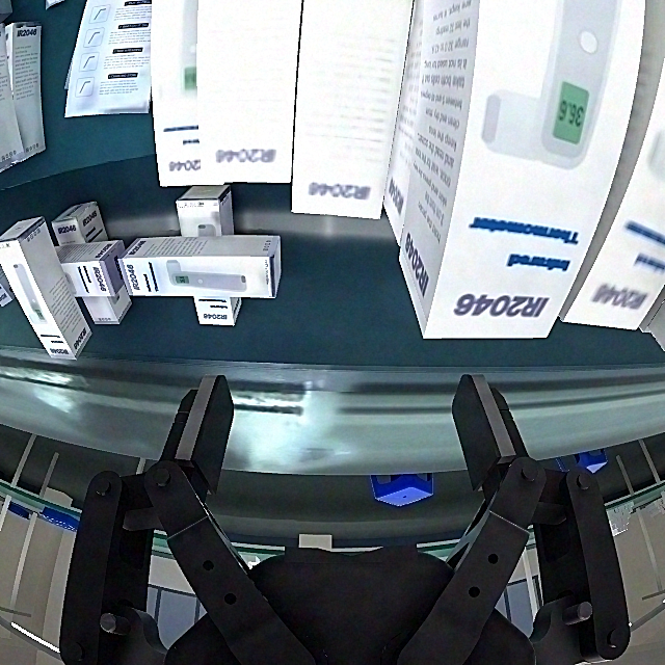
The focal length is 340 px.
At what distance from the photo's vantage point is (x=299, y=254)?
1.351 ft

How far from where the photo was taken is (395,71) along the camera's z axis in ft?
0.395

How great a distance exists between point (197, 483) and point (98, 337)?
56.3 centimetres

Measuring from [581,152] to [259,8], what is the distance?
0.140 metres

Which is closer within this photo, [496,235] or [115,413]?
[496,235]

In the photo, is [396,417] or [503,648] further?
[396,417]

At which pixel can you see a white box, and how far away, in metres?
(499, 184), 0.069 metres

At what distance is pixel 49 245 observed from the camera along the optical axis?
0.887ft

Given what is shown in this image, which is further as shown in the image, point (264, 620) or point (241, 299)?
point (241, 299)

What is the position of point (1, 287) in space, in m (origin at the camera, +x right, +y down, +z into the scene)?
(-0.538, -0.073, 0.362)

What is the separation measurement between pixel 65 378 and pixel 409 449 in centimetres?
79.9

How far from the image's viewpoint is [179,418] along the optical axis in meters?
0.101

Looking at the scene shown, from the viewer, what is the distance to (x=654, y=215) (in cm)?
6.8

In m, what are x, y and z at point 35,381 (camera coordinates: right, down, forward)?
(-0.715, 0.119, 0.593)

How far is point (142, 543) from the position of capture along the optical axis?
0.078m

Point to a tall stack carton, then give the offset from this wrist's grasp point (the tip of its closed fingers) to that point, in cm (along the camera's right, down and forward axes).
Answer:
[342, 72], offset (0.0, -13.5, -0.4)

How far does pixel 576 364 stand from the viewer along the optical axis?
0.569m

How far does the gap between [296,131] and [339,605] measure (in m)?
0.177

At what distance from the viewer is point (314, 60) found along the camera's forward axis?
0.118 metres
